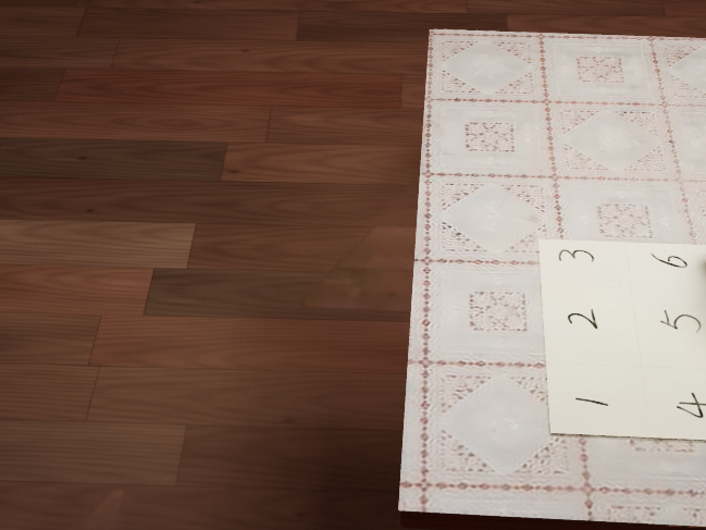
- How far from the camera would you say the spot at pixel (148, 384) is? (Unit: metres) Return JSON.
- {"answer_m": 2.21}
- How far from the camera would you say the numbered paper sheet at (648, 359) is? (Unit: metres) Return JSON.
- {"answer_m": 1.19}
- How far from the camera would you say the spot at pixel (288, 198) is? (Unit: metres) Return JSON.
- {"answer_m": 2.58}
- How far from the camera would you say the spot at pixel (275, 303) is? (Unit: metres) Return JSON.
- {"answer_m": 2.36}
